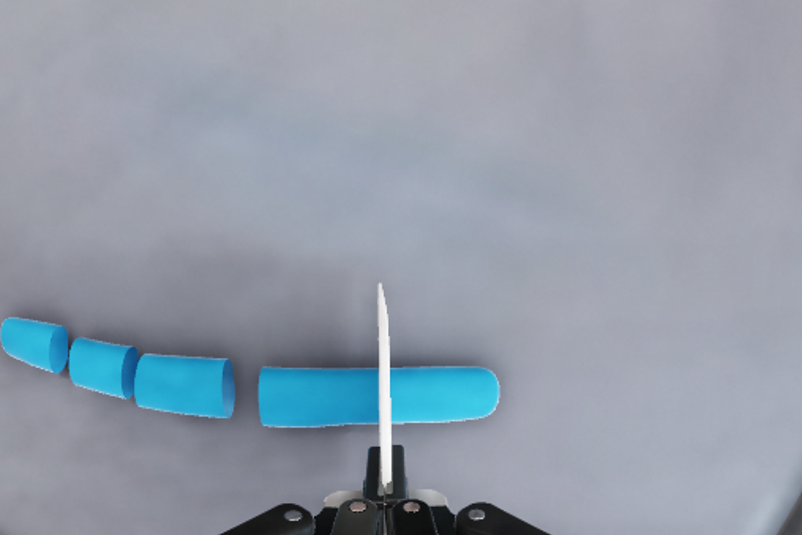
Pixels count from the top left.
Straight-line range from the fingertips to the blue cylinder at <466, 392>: 7 centimeters.
